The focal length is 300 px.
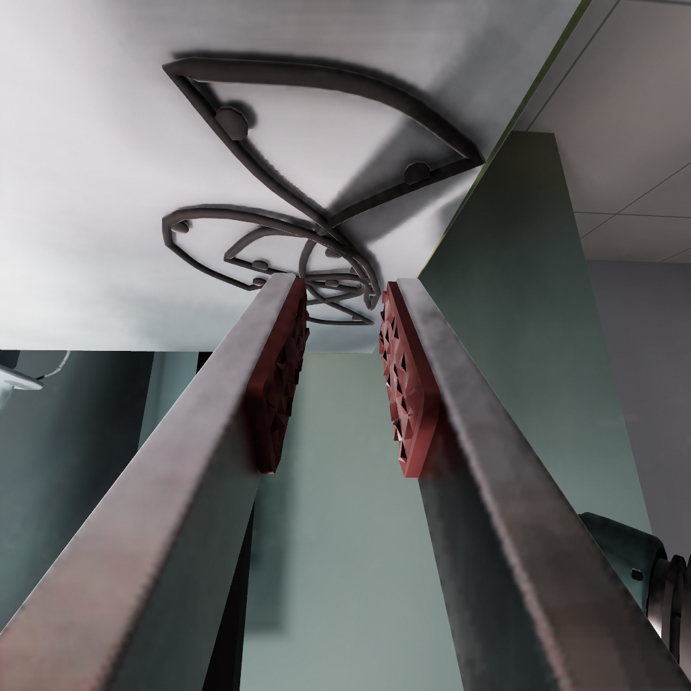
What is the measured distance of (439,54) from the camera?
45mm

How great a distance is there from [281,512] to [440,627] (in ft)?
1.12

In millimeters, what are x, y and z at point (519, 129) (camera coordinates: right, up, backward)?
(495, 616, -842)

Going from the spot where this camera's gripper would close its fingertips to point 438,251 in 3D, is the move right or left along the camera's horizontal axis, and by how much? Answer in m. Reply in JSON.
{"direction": "right", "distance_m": 0.227}

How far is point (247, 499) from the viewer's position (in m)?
0.04

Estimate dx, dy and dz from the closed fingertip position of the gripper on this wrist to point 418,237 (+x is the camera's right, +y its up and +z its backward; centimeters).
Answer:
(2.2, 2.5, -1.8)

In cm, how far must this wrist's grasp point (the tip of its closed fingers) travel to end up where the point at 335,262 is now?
3.9

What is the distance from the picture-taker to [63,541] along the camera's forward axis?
0.53 meters

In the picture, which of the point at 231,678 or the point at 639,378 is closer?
the point at 231,678

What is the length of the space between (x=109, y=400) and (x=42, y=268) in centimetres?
65.8

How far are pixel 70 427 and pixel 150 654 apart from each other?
28.35 inches

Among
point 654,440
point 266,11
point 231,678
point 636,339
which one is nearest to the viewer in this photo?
point 266,11

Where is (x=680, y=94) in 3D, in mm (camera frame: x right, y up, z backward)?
(850, 638, -750)

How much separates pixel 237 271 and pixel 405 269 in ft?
0.21

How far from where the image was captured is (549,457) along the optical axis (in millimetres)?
607

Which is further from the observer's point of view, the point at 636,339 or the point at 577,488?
the point at 636,339

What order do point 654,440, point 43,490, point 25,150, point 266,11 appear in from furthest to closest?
point 654,440
point 43,490
point 25,150
point 266,11

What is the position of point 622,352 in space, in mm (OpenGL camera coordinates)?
(1348, -34, -1439)

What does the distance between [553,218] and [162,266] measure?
0.95 metres

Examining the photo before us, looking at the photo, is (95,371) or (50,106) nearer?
(50,106)

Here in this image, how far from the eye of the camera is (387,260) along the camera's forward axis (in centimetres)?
10.4

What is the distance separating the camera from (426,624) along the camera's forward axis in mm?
518

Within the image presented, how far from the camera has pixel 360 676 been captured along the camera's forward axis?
19.40 inches

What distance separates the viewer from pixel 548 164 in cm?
81.8

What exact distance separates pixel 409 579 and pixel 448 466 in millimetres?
656

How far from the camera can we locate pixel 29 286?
0.12 metres

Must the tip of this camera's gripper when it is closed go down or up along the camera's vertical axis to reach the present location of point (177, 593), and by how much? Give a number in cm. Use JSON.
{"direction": "down", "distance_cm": 2.6}
